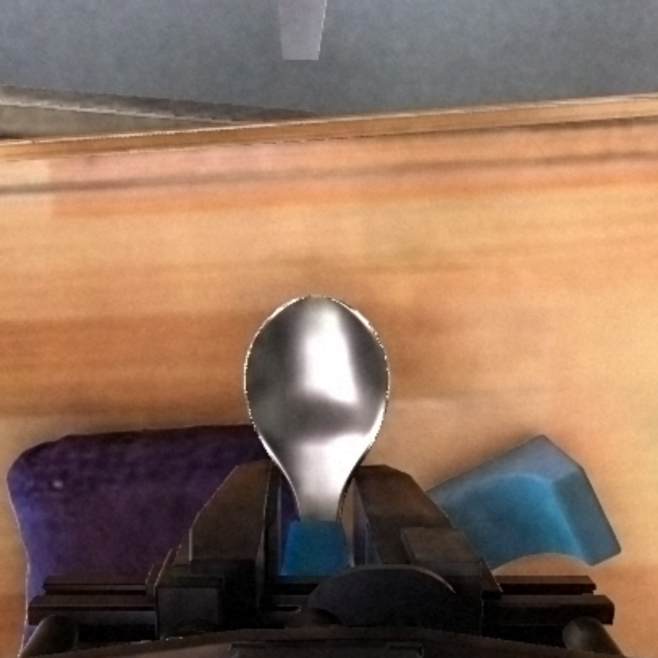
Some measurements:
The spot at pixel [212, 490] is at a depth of 18.3 cm.
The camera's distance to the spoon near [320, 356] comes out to 13.9 cm.
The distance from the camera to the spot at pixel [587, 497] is 18.0 cm.
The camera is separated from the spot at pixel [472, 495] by 19.8 cm.
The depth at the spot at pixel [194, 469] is 18.3 cm.
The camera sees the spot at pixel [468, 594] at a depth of 10.6 cm.
